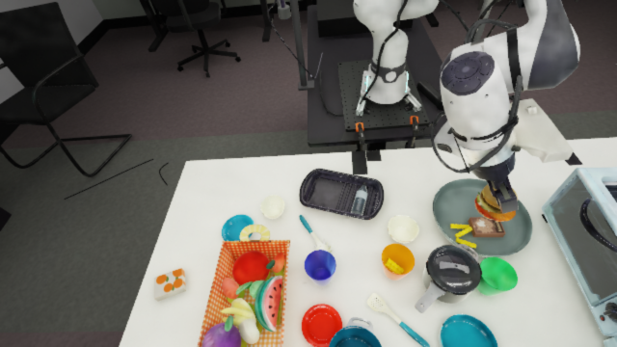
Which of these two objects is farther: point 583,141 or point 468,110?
point 583,141

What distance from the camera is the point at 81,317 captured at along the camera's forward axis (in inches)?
61.93

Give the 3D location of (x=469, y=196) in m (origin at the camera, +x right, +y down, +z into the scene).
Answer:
(0.481, 0.068, 0.909)

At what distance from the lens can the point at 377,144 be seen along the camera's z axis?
1.38 metres

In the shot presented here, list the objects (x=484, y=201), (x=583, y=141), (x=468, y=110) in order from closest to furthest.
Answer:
(x=468, y=110) < (x=484, y=201) < (x=583, y=141)

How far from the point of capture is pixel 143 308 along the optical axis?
79.0 cm

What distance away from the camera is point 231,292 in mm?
715

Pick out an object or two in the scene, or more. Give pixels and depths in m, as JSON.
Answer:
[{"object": "orange cup", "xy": [400, 253], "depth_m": 0.774}, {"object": "black tray", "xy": [340, 186], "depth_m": 0.982}, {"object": "green cup", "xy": [500, 276], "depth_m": 0.728}, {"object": "small box", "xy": [176, 278], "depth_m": 0.813}, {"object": "small clear bottle", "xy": [359, 196], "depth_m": 0.910}]

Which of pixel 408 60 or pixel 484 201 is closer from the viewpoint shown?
pixel 484 201

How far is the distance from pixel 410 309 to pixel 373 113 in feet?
2.31

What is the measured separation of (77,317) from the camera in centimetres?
157.5

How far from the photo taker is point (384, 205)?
0.92 meters

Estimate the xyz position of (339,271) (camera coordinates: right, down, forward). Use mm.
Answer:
(83, 260, 805)

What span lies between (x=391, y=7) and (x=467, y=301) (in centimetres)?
81.4

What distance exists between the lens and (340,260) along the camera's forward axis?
0.82 metres

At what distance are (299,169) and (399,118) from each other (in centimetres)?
42.3

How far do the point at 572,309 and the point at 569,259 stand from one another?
113 millimetres

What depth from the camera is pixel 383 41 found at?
38.09 inches
